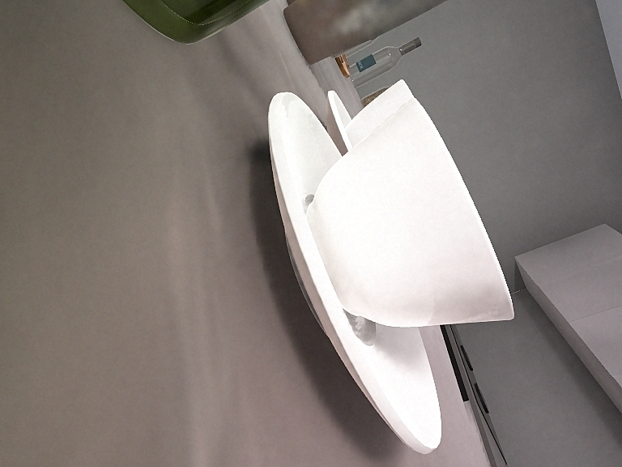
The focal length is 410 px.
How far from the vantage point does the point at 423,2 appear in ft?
1.32

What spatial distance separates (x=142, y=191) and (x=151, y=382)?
0.126ft

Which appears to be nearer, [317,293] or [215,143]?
[317,293]

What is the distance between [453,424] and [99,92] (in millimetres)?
364

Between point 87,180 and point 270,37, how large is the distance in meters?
0.27

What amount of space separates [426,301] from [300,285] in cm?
4.3

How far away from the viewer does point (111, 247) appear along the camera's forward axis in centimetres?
6.9

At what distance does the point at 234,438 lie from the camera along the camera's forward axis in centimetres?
7.8

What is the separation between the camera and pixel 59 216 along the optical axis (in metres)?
0.06

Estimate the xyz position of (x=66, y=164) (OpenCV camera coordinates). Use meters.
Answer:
(-0.041, -0.011, 0.068)

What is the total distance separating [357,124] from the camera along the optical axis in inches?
12.02

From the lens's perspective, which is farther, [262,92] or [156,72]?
[262,92]

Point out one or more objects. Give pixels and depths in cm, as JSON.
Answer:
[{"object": "white saucer", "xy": [371, 353], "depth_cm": 15.4}, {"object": "white cup", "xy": [385, 266], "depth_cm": 13.0}, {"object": "clear bottle", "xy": [360, 75], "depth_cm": 154.0}]

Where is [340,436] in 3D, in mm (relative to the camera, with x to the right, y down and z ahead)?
(9, 62, 124)

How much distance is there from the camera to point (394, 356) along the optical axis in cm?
17.9

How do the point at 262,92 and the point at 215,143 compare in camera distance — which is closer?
the point at 215,143

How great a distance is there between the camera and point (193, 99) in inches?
4.97

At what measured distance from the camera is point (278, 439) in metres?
0.09
